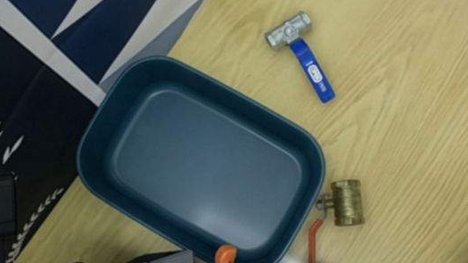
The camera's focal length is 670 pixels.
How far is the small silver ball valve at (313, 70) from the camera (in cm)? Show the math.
Actual span: about 10.3 cm
Edges: (282, 21), (331, 98)
Span in pixels = sqrt((331 - 282)^2 + (98 - 21)^2) = 91 px
Depth = focal length * actual span / span in pixels = 670 * 10.3 / 91 = 75.8 cm
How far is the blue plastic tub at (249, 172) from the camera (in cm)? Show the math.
Actual span: about 24.7 cm
Edges: (99, 106), (303, 222)
Span in pixels = sqrt((303 - 99)^2 + (222 - 106)^2) = 235 px
Depth = focal length * actual span / span in pixels = 670 * 24.7 / 235 = 70.4 cm
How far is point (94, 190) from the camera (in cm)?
68.2
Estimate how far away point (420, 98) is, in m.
0.751
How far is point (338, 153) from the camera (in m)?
0.743
